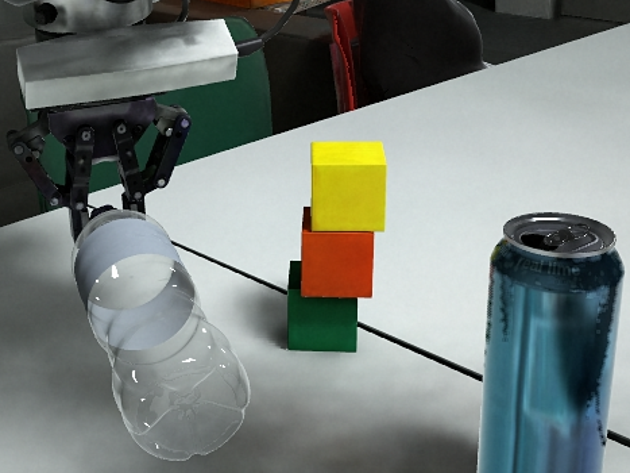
How wide does the yellow block at pixel (x=347, y=164) measure? (in cm) Digits only. -> 4.9
Which of the red block at pixel (x=346, y=270) and the clear plastic bottle at pixel (x=154, y=327) is at the greater distance from the camera? -> red block
How distant is the clear plastic bottle at pixel (x=154, y=327) from the yellow block at pixel (x=347, y=164)? (in cm) Digits only. -> 19.2
